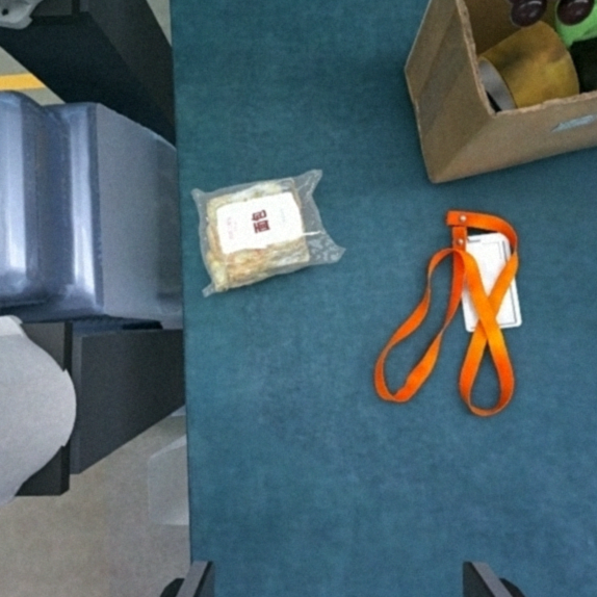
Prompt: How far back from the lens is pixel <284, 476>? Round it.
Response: About 45 cm.

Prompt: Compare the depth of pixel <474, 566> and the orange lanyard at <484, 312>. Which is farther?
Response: The orange lanyard at <484, 312>.

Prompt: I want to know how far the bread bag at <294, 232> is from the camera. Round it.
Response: About 40 cm.

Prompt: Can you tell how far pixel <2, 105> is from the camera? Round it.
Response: About 45 cm.

